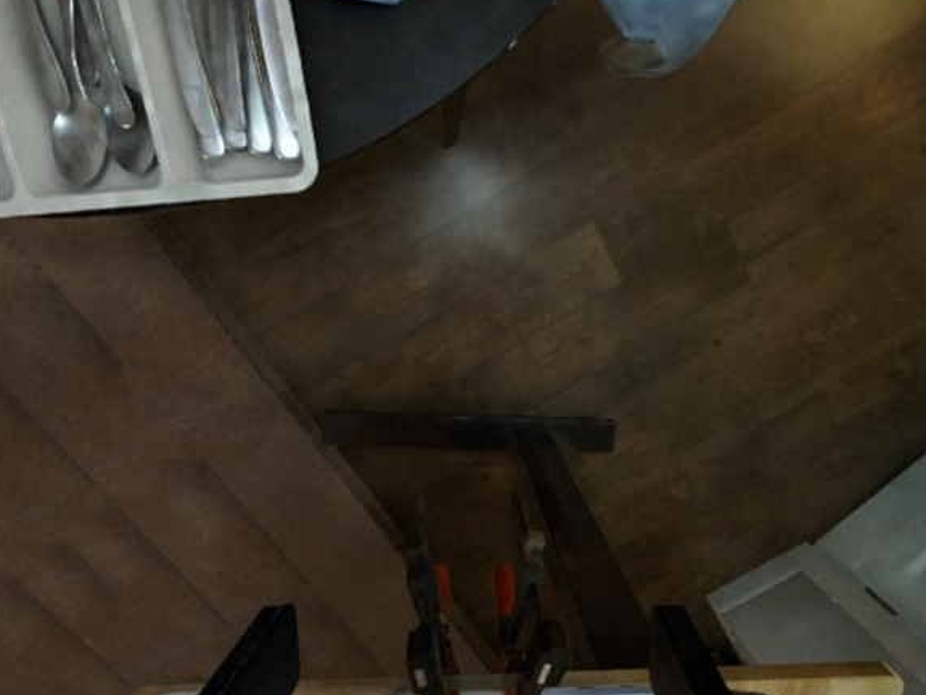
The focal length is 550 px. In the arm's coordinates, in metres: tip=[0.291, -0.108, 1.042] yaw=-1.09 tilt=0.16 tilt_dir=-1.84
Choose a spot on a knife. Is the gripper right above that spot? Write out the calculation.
Knife: at (172, 2)
Spot straight below the gripper: (444, 270)
Offset right in the image ≈ -0.180 m
Offset up in the image ≈ 0.238 m
Image right, in the arm's axes = (cos(yaw), sin(yaw)) = (cos(-1.09), sin(-1.09)) = (0.462, -0.887)
Image up, in the arm's axes = (-sin(yaw), cos(yaw)) = (0.887, 0.462)
Move = offset right × image right + offset up × image up = -0.180 × (0.462, -0.887) + 0.238 × (0.887, 0.462) = (0.128, 0.270) m
New position = tip + move = (0.291, -0.108) + (0.128, 0.270) = (0.419, 0.162) m
Length of the move = √(0.128² + 0.270²) = 0.299 m
Lined up (within 0.02 m)? 0.299 ≥ 0.02, so no
